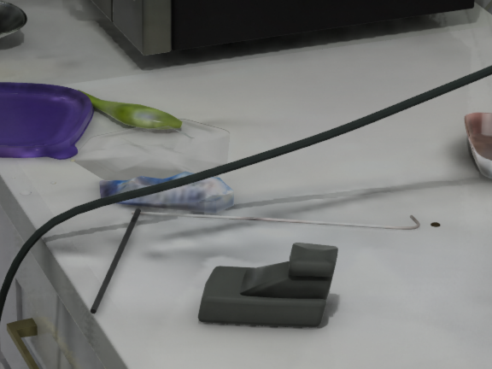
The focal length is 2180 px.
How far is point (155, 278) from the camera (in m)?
1.961
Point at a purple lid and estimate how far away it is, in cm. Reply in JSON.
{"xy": [7, 124], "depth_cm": 225.5}
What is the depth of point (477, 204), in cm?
209.5
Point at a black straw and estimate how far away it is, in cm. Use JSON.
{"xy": [105, 280], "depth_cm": 194.4}
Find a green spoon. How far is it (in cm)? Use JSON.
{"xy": [125, 111], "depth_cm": 224.9}
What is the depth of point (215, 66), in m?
2.407
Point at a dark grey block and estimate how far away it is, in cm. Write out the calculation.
Pixel: (242, 292)
Edge pixels: (206, 281), (330, 285)
Span in the image = sqrt((330 - 206)**2 + (285 - 281)**2) = 124 px
Actual span ~ 10.9 cm
Depth = focal length * actual span / span in the image = 2180 * 10.9 / 124 = 191.6 cm
